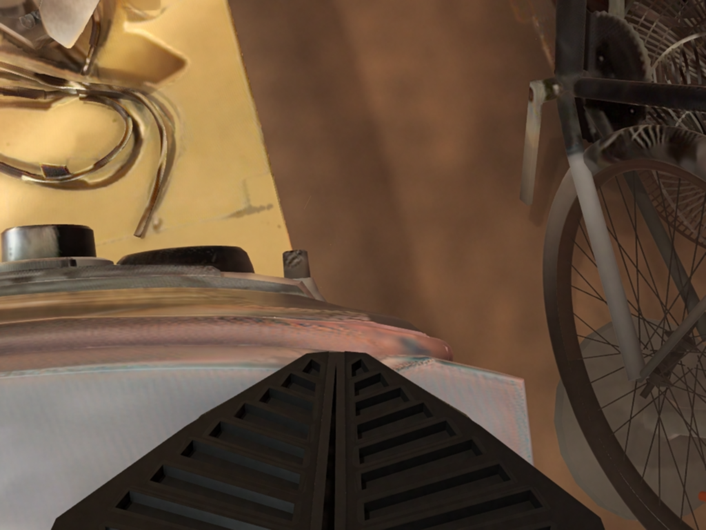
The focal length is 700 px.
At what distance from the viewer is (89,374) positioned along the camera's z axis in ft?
0.486

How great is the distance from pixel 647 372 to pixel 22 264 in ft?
2.704

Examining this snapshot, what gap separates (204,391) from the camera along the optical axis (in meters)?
0.153

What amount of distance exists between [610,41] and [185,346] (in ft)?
3.266

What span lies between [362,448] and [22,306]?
0.465 feet

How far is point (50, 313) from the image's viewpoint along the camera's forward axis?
0.177m

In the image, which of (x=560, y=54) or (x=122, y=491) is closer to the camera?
(x=122, y=491)

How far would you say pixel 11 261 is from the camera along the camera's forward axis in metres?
0.276

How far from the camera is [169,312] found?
180 millimetres

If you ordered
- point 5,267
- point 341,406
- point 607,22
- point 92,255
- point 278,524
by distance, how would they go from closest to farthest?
point 278,524 → point 341,406 → point 5,267 → point 92,255 → point 607,22

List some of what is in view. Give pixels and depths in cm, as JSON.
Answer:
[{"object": "black bicycle", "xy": [595, 100], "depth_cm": 106.9}]

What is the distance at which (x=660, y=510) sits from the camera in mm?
1068

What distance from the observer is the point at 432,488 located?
0.239 feet

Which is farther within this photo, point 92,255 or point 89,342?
point 92,255

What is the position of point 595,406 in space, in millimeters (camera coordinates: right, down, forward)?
(415, 243, 1205)

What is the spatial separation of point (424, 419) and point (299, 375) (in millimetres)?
19

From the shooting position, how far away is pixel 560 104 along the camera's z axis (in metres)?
1.048

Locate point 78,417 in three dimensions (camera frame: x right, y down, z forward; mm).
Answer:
(-57, 32, 147)
